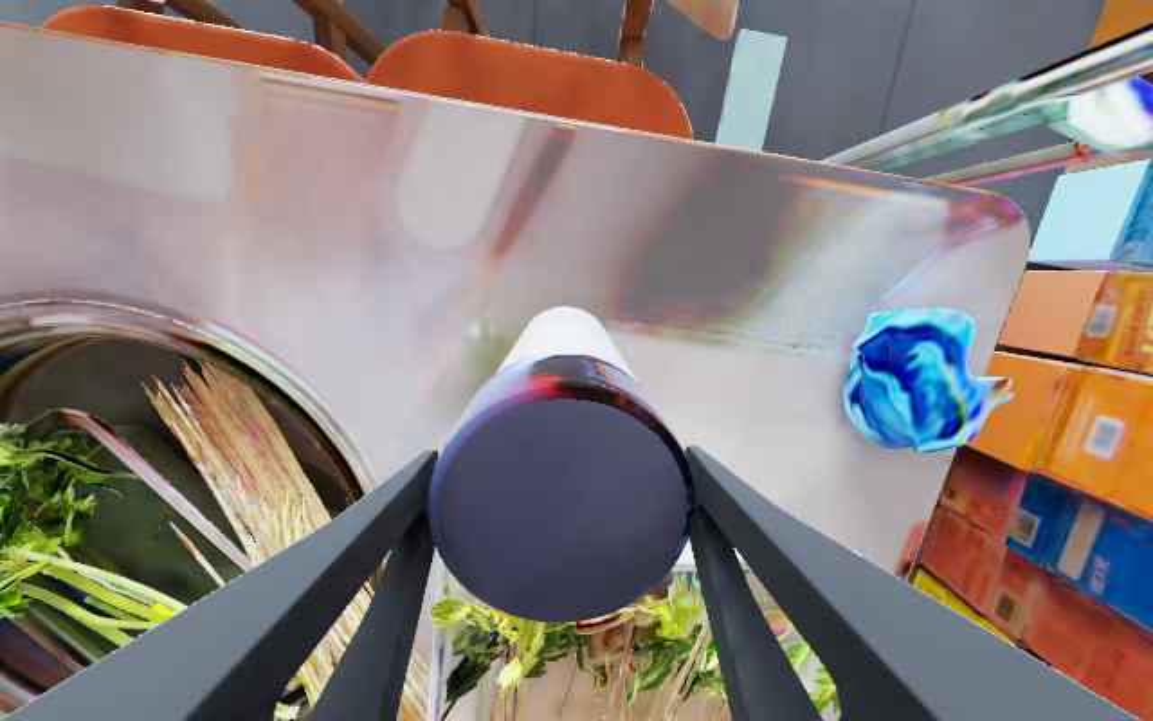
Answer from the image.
### I'd like to know the width of the short dark cylinder.
about 6.3 centimeters

